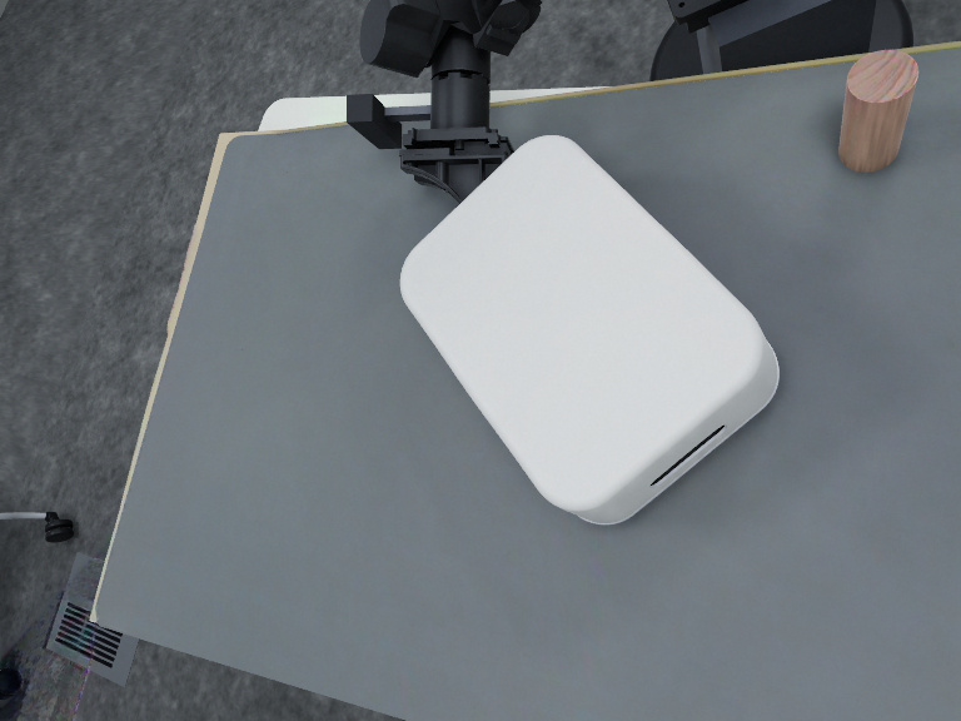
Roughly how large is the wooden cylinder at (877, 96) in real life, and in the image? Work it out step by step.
Physical size ≈ 9.9 cm
Edges: (859, 171), (889, 50)
Size in the image = √((889 − 859)² + (171 − 50)²) = 125 px
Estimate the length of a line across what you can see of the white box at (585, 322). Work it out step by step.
Physical size ≈ 19.3 cm
Edges: (480, 410), (681, 244)
Size in the image = √((681 − 480)² + (410 − 244)²) = 261 px
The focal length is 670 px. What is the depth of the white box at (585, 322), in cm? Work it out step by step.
Depth = focal length × physical size ÷ size in the image = 670 × 19.3 ÷ 261 = 49.5 cm
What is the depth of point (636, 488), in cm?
48.6
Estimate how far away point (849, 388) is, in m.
0.508
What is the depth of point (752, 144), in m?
0.596
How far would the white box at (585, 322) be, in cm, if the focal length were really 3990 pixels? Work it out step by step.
Depth = focal length × physical size ÷ size in the image = 3990 × 19.3 ÷ 261 = 295.0 cm
